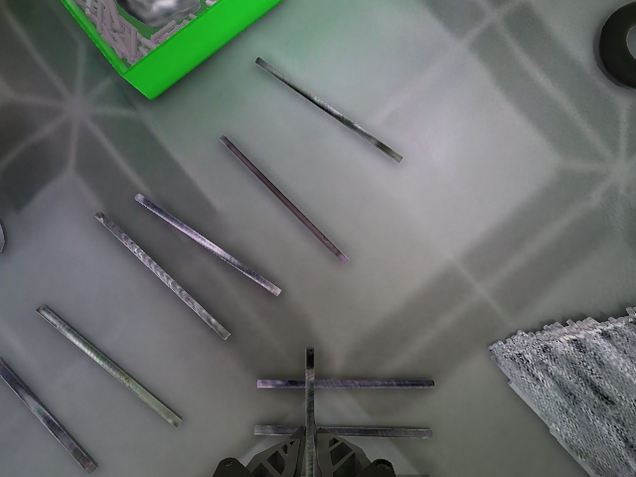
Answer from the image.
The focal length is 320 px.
The estimated distance from the thin rod located at <311, 418> to the surface at <174, 42> is 22.7 cm.
In camera coordinates, the surface at <174, 42> has a depth of 18.5 cm.
Of the surface at <155, 267> and the thin rod located at <311, 418>, the shallower in depth is the thin rod located at <311, 418>.
The depth of the green tray located at <198, 40> is 19.6 cm.
By my estimate, the surface at <581, 337> is 20.1 cm from the camera.
